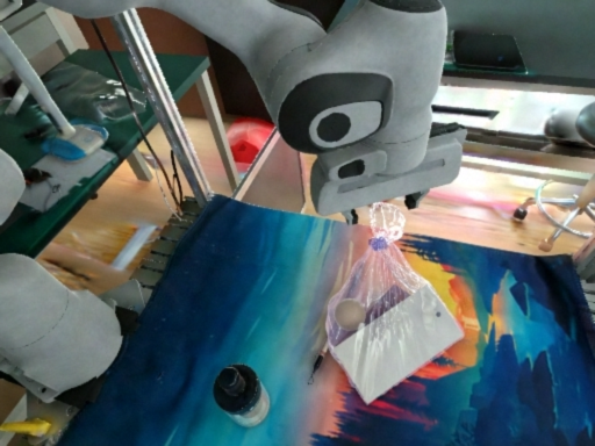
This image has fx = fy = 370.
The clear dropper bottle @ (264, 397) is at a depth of 55.4 centimeters.
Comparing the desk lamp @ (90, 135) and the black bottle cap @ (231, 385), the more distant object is the desk lamp.
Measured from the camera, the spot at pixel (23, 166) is 106.7 centimeters away.
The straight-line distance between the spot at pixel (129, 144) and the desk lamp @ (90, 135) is 11.5 centimeters.
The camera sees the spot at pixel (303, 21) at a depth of 38.2 centimeters.
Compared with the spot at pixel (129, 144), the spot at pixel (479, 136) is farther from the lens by 90.1 centimeters.
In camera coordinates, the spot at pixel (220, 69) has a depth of 214.4 centimeters.
